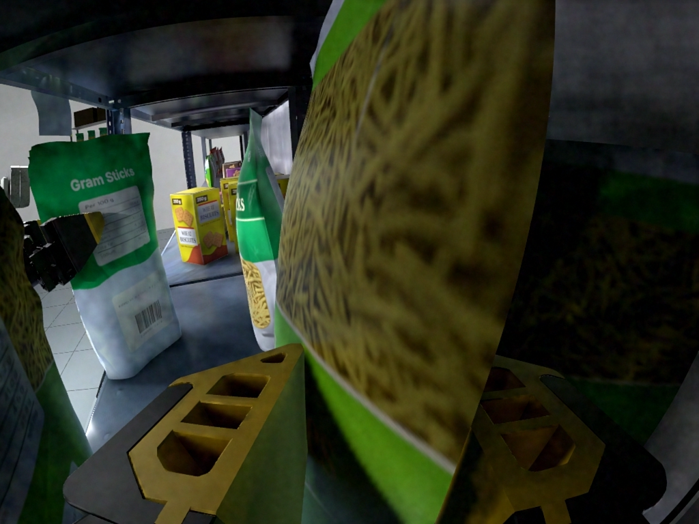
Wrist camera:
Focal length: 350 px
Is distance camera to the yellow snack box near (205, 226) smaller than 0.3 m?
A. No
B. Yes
A
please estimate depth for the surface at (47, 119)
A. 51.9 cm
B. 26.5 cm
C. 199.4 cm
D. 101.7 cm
B
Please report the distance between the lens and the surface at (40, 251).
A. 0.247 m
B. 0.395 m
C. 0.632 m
A
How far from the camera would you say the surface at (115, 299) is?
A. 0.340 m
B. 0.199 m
A
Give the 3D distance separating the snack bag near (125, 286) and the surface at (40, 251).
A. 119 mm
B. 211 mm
A
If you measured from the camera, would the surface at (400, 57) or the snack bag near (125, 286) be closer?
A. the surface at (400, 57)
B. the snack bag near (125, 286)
A
